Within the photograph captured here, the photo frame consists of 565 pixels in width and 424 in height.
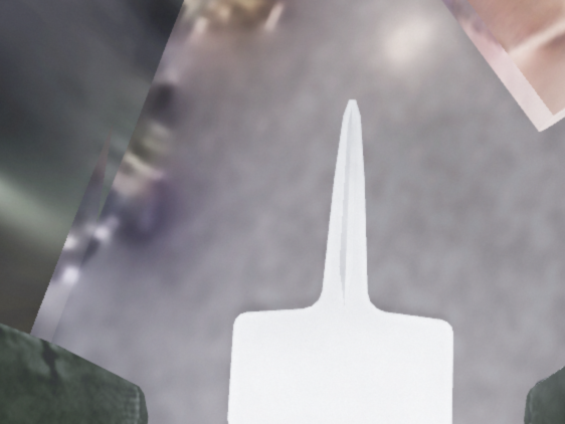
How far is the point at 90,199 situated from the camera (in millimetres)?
131

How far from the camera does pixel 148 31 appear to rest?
0.454 ft

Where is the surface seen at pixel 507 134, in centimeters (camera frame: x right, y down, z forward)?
(6.8, -2.3, 11.6)

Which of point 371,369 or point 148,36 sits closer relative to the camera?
point 371,369

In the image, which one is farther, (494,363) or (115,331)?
(115,331)

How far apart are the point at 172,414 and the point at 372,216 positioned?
0.266 feet

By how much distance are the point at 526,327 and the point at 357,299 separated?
5.0 cm

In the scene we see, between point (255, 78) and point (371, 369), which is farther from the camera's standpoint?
point (255, 78)

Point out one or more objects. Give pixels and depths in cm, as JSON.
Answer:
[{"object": "tag", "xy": [321, 358], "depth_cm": 10.9}]

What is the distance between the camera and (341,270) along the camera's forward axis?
114mm

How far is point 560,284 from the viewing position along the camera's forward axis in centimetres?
10.3

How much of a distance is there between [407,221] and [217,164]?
5.9cm

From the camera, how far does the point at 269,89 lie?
0.132 meters

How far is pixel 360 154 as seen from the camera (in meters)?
0.121

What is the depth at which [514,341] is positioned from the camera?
4.00 inches

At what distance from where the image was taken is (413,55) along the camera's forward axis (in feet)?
0.414

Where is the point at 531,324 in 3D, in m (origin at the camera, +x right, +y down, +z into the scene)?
(0.072, 0.032, 0.102)

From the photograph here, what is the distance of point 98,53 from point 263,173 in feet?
0.171
